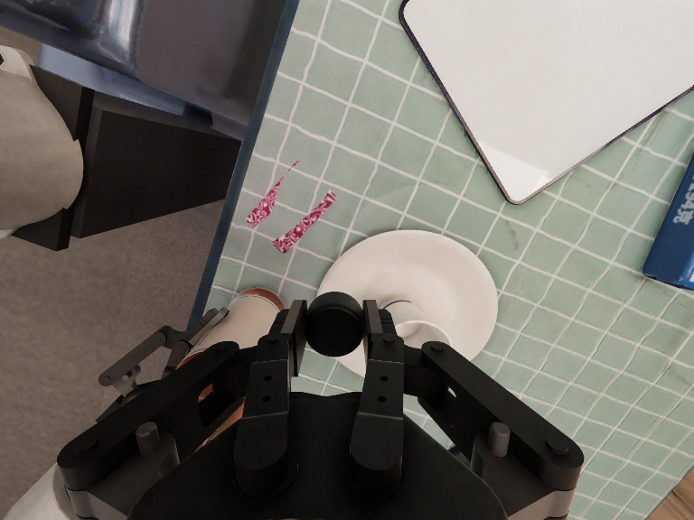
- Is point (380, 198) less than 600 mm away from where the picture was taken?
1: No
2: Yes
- 2
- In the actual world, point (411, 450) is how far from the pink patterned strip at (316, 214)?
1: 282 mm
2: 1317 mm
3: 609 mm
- 1
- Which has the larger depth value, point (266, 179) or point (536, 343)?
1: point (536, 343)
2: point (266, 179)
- 1
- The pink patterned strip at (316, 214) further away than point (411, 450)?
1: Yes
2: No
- 1
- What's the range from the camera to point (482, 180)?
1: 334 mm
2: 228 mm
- 1
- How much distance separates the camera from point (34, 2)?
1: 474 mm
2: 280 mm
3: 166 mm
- 2
